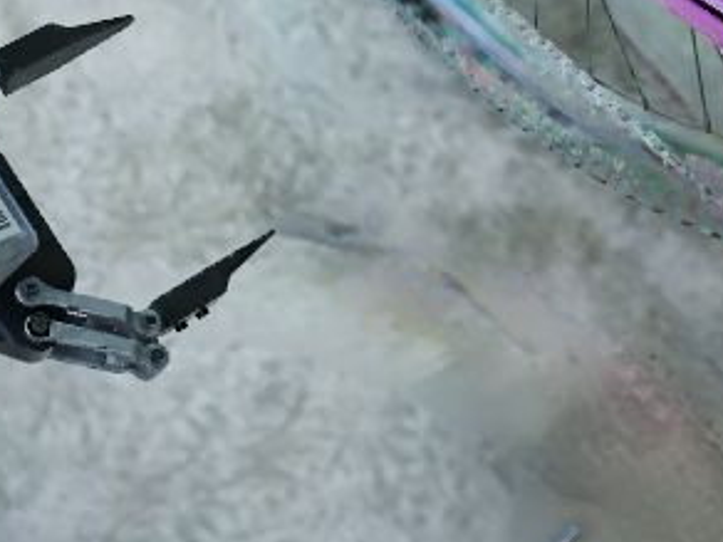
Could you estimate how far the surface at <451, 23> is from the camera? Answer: 92.1 cm.
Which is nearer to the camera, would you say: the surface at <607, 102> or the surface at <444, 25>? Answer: The surface at <607, 102>.
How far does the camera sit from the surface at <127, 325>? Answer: 52.0 cm.
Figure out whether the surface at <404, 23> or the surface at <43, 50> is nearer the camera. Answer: The surface at <43, 50>.
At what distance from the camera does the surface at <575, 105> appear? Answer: 87.4 cm.
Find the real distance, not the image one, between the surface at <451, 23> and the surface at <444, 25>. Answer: 0.5 cm.
